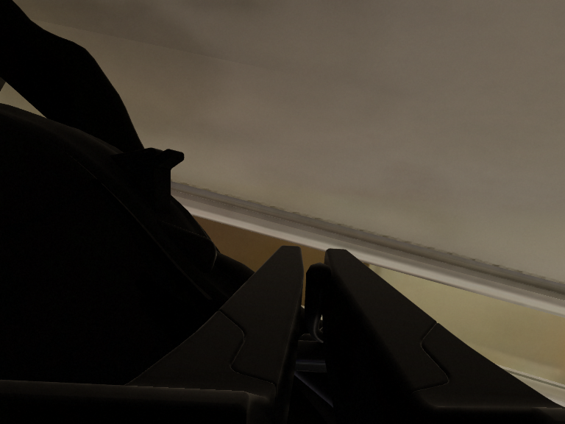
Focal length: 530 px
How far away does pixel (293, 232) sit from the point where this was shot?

66.2 cm

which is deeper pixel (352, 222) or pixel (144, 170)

pixel (352, 222)

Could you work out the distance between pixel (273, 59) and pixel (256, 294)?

28.8 cm

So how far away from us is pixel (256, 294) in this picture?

8.1 cm

